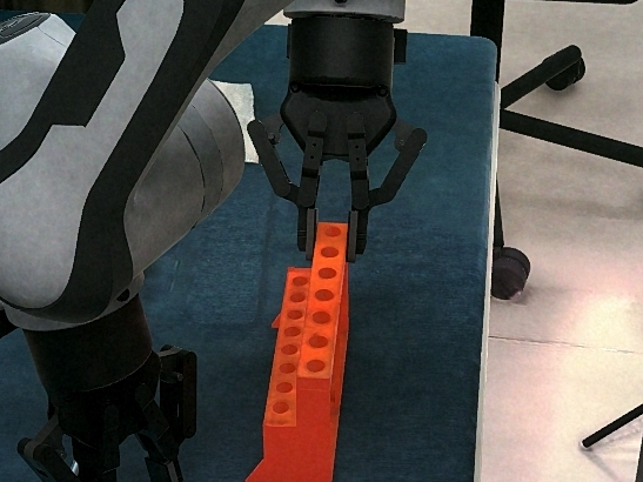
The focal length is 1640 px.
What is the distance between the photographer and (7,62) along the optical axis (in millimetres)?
914

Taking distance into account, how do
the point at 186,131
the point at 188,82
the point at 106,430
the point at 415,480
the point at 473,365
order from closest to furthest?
the point at 188,82
the point at 186,131
the point at 106,430
the point at 415,480
the point at 473,365

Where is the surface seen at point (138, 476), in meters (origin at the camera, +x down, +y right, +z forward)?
(0.164, -0.127, 1.137)

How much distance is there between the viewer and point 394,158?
4.762 feet

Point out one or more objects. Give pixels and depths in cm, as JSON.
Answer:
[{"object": "orange holder", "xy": [308, 433], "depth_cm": 109.5}]

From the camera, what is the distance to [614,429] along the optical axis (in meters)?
2.171

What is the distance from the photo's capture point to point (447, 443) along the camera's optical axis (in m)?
1.164

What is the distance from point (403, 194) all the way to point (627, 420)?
2.867 ft

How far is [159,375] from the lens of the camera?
1063mm

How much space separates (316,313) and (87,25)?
393 mm

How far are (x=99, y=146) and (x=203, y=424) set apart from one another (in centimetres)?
42.7

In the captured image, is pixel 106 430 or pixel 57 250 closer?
pixel 57 250

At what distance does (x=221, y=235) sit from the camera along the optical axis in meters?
1.360

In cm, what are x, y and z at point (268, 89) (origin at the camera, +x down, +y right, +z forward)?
(-14.2, -5.0, 154.3)

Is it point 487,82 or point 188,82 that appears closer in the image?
point 188,82

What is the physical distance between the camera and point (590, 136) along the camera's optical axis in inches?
102.08

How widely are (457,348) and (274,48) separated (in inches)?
18.56

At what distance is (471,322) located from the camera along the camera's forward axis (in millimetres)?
1270
